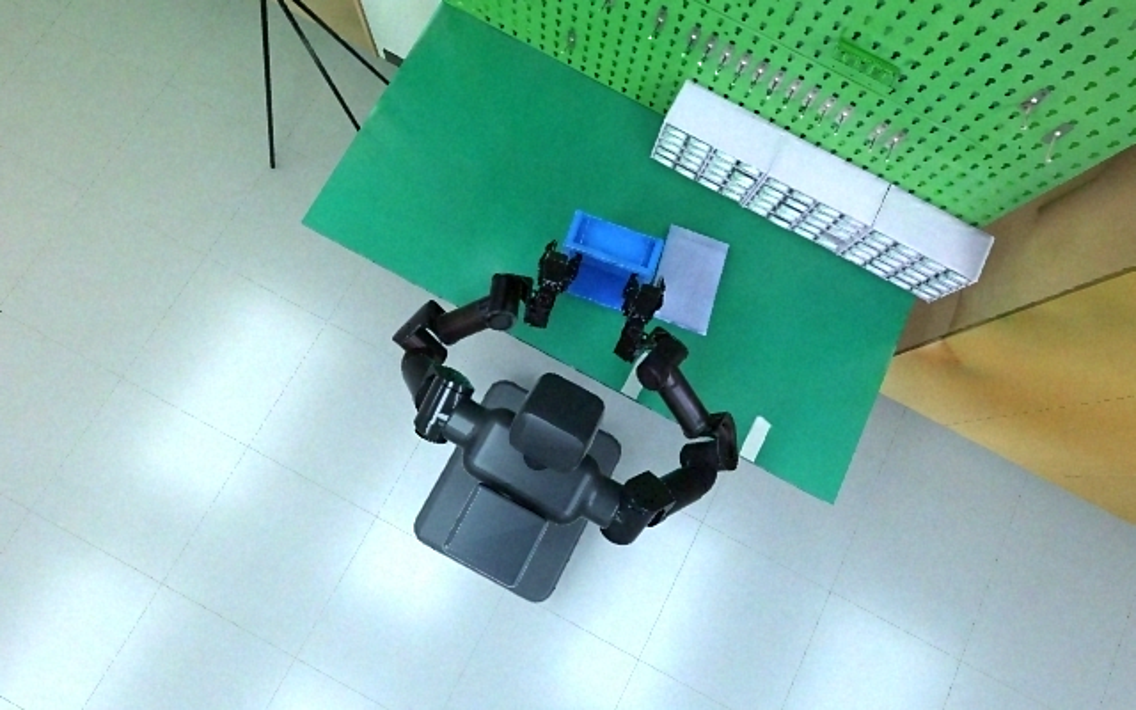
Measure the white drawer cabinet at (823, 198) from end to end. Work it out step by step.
True size ≈ 33.1 cm
Edge pixels: (768, 171), (873, 223)
Size in pixels = sqrt((873 - 768)^2 + (223 - 171)^2) = 117 px
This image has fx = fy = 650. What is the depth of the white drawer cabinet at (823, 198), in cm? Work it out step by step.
Distance = focal length * true size / size in pixels = 650 * 33.1 / 117 = 183.9 cm
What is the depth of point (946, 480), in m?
2.820
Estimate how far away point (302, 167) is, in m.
2.894
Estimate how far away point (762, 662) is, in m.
2.626
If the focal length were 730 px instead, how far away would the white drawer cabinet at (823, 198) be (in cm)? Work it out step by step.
Distance = focal length * true size / size in pixels = 730 * 33.1 / 117 = 206.5 cm
